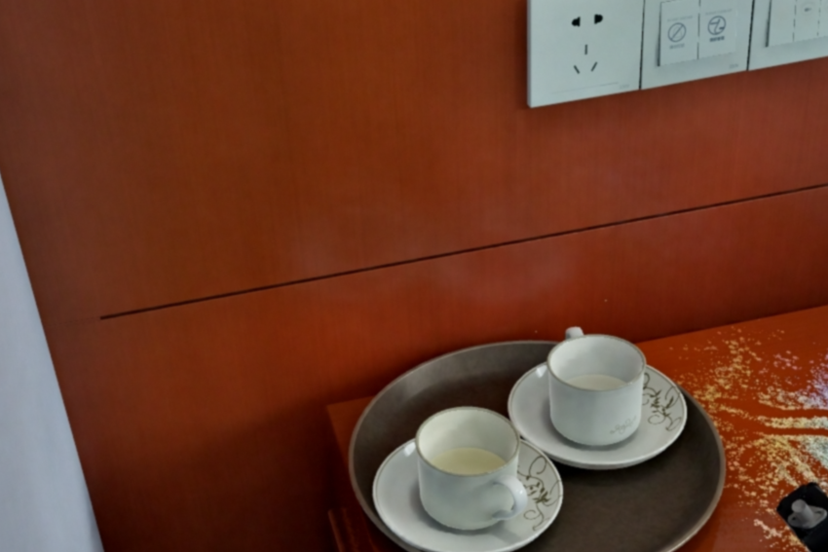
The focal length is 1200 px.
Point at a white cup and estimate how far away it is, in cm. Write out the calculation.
Pixel: (592, 379)
Opposite edges: (588, 444), (599, 335)
Span in the image = sqrt((599 - 588)^2 + (444 - 335)^2) = 110 px
Physical span ≈ 8.7 cm
Depth = focal length * physical span / span in the image = 1200 * 8.7 / 110 = 94.9 cm
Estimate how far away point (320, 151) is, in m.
0.887
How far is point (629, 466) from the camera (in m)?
0.899
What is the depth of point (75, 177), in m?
0.854
